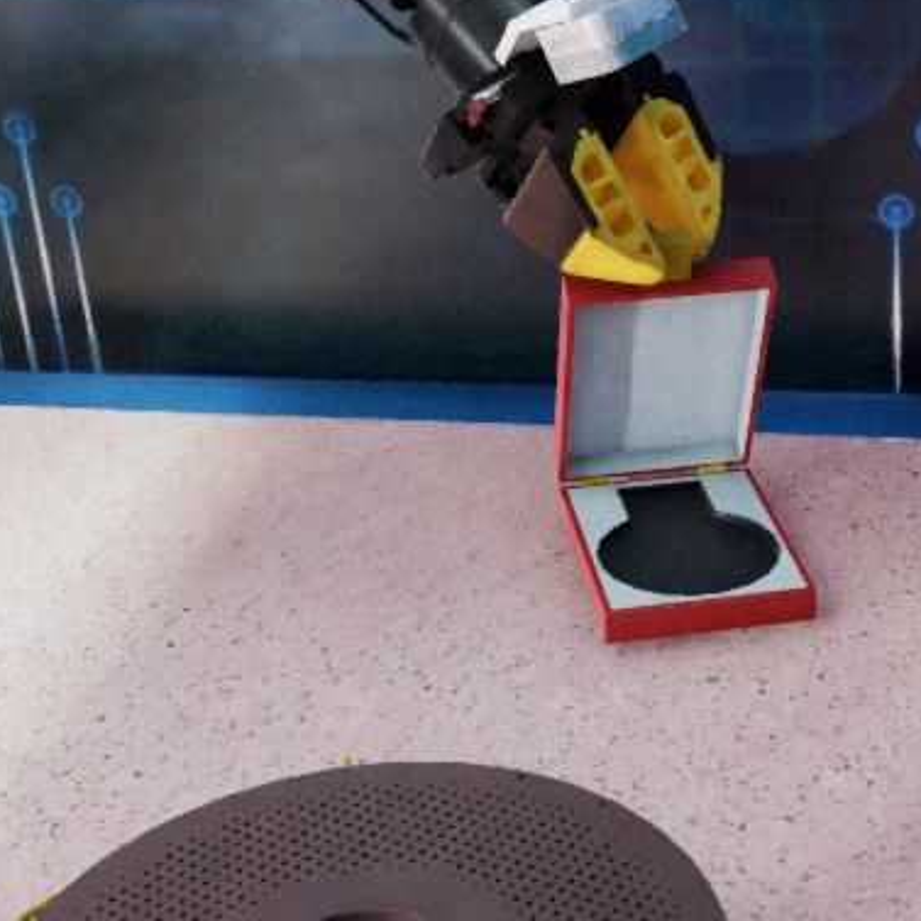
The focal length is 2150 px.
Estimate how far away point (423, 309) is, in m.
1.104
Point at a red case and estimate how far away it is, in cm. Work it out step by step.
Pixel: (621, 355)
Opposite edges: (554, 448), (754, 423)
Span in the image = √((754 - 554)² + (448 - 423)²) = 202 px
Actual span ≈ 8.8 cm
Depth = focal length · actual span / span in the image = 2150 · 8.8 / 202 = 93.7 cm
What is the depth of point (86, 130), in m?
1.091
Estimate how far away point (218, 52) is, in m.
1.059
